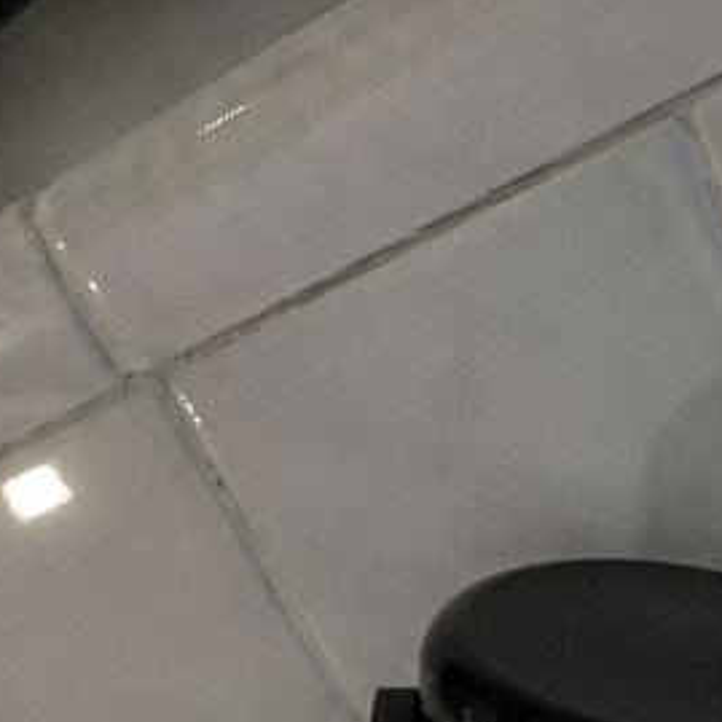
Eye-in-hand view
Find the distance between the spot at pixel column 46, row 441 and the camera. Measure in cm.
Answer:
22.6
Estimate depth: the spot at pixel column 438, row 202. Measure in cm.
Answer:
19.8
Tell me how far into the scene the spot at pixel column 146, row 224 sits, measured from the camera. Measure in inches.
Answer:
8.2
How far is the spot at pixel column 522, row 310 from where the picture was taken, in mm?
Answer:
198
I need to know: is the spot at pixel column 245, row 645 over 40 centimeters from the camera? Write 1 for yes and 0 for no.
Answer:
0
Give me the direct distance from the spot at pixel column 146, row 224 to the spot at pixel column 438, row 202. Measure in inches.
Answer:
2.2
